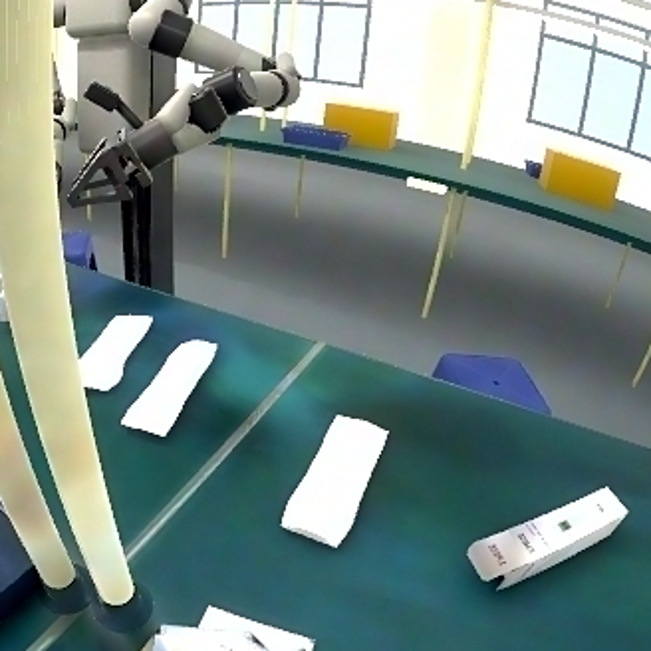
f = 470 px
Question: At what distance from the camera does the white packet at pixel (318, 505) appear?
A: 910 mm B: 623 mm C: 426 mm
Answer: C: 426 mm

Question: Tell me whether pixel (318, 550) is closer to the camera than pixel (336, 141).
A: No B: Yes
Answer: B: Yes

Question: What's the depth to pixel (590, 467)?
A: 349 mm B: 544 mm C: 849 mm D: 1325 mm
Answer: B: 544 mm

Question: How far is pixel (221, 38) from me, looking through this camera?
A: 358 mm B: 751 mm
Answer: B: 751 mm

Question: Depth of pixel (316, 580) from the viewer?
A: 378 mm B: 195 mm
Answer: A: 378 mm

Question: What's the camera's distance to pixel (366, 524)?
A: 440 mm B: 831 mm C: 1568 mm D: 2960 mm
Answer: A: 440 mm

